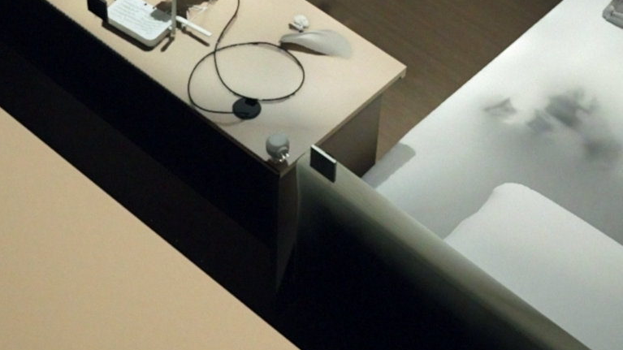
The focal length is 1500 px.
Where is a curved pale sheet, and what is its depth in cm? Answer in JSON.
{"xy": [314, 42], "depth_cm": 451.4}
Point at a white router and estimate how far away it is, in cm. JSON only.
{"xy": [130, 6], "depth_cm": 462.0}
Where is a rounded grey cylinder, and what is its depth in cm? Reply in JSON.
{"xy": [276, 143], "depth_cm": 418.0}
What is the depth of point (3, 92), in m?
5.441
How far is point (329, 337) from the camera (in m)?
4.714
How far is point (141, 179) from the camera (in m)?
5.155
